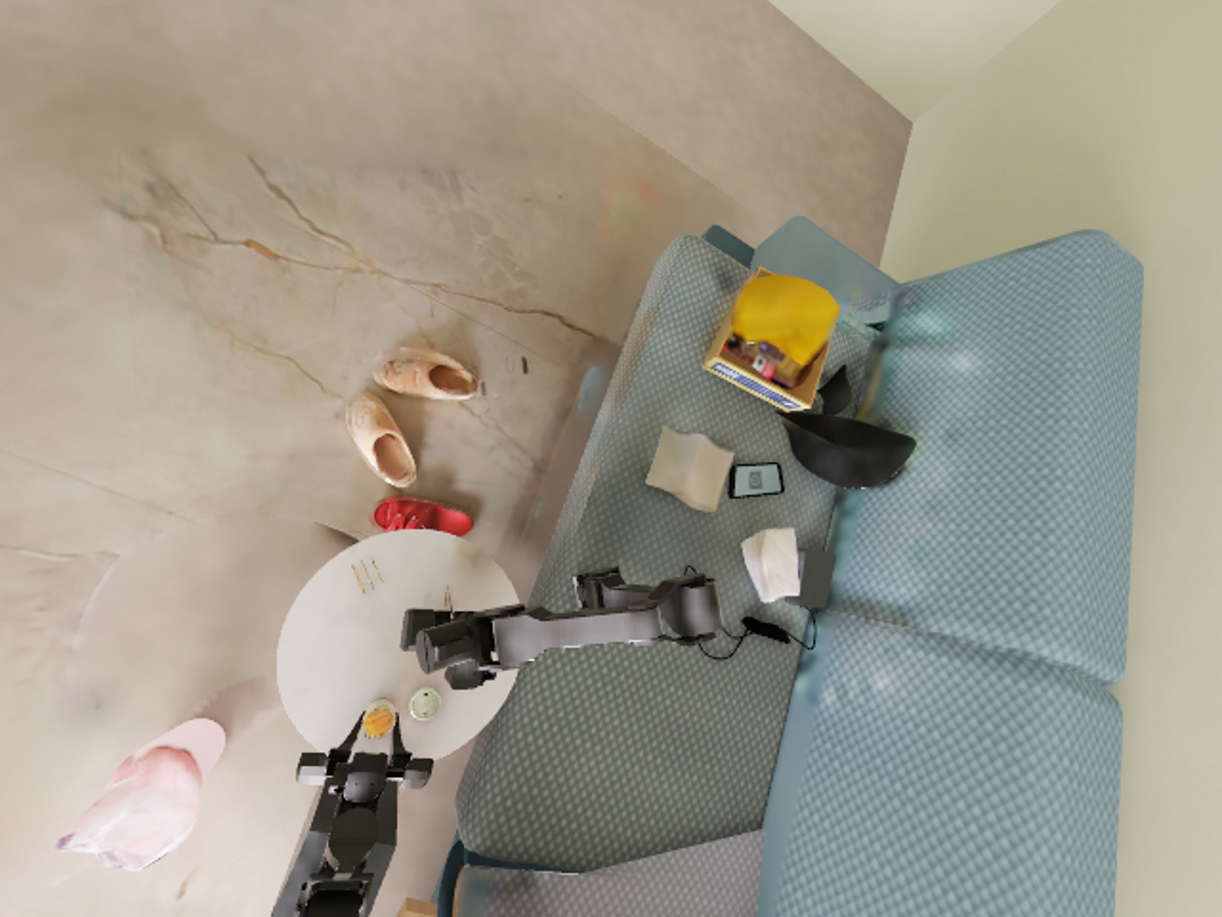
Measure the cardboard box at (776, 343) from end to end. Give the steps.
Physical size ≈ 32.1 cm
Endpoints: (752, 393), (808, 281)
Size in the image = √((808 − 752)² + (393 − 281)²) = 125 px
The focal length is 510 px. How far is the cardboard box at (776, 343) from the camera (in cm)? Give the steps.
Depth = focal length × physical size / size in the image = 510 × 32.1 / 125 = 131.0 cm
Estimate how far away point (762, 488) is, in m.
1.217
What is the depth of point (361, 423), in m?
1.260
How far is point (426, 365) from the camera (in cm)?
133.2
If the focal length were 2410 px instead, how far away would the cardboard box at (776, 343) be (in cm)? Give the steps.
Depth = focal length × physical size / size in the image = 2410 × 32.1 / 125 = 618.9 cm
